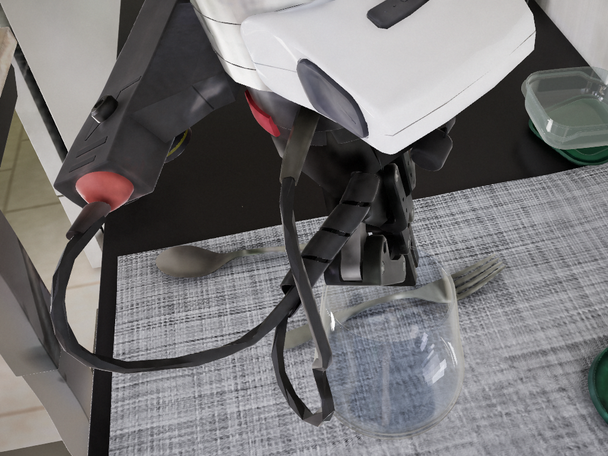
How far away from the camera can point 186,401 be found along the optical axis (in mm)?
479

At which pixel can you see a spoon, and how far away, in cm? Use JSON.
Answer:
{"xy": [199, 266], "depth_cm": 56.3}

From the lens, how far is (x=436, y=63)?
20.5 centimetres

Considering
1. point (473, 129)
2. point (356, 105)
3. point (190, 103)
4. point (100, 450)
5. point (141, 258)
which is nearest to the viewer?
point (356, 105)

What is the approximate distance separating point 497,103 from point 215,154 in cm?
28.5

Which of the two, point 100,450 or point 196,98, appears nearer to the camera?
point 196,98

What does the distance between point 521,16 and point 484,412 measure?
307 millimetres

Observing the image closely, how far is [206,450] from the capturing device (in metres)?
0.452

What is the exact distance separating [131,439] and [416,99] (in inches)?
13.76

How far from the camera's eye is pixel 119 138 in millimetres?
258

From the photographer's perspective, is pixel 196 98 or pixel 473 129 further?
pixel 473 129

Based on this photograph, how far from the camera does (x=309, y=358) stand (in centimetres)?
49.3

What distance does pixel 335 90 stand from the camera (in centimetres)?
21.3

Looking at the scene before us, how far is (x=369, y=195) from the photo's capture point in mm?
278

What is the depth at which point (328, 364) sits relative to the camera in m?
0.231

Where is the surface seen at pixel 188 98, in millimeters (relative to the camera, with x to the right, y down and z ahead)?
(-46, -52, 274)

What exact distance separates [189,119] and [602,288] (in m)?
0.366

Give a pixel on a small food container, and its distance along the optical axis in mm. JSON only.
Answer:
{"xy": [581, 111], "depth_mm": 650}

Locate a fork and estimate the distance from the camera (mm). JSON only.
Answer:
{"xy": [481, 276], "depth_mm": 516}

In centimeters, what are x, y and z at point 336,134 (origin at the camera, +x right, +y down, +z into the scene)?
(1.3, -3.7, 27.3)
